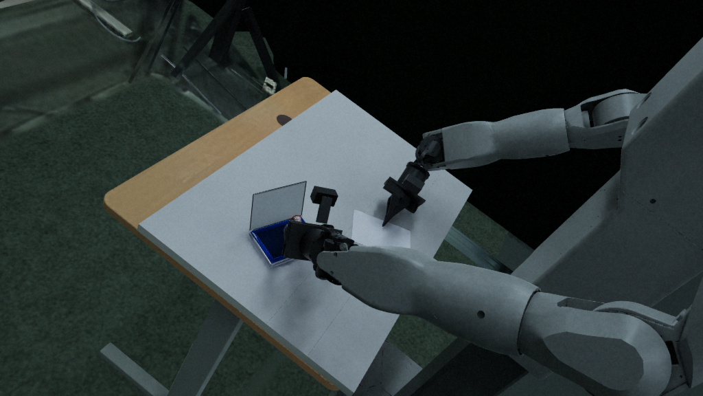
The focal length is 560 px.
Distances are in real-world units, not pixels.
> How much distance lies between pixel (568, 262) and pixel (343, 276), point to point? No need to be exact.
39 cm
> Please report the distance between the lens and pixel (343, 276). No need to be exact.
86 cm
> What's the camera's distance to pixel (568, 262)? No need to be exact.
94 cm
